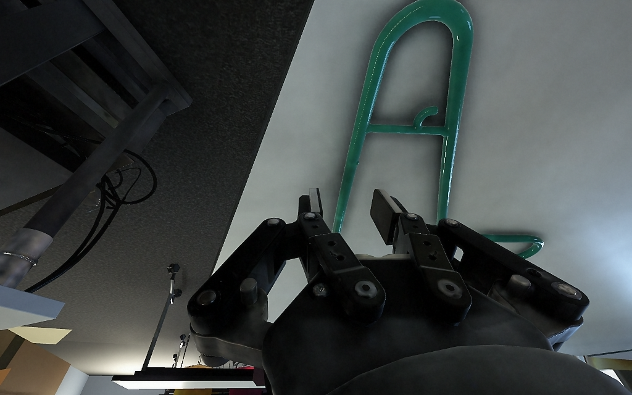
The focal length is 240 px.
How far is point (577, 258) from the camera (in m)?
0.298
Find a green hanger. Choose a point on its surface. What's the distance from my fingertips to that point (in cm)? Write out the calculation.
Where the fingertips would meet: pixel (344, 199), depth ≈ 17.1 cm
Green hanger: pixel (408, 14), depth ≈ 9.9 cm
Ahead = object depth − fingertip depth = 9.9 − 17.1 = -7.2 cm
Right of the fingertips ≈ 1.8 cm
Down from the fingertips ≈ -7.7 cm
Straight-line distance = √(ahead² + right² + down²) = √((-7.2)² + 1.8² + (-7.7)²) = 10.7 cm
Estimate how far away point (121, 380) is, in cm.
134.5
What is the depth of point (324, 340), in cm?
6.5
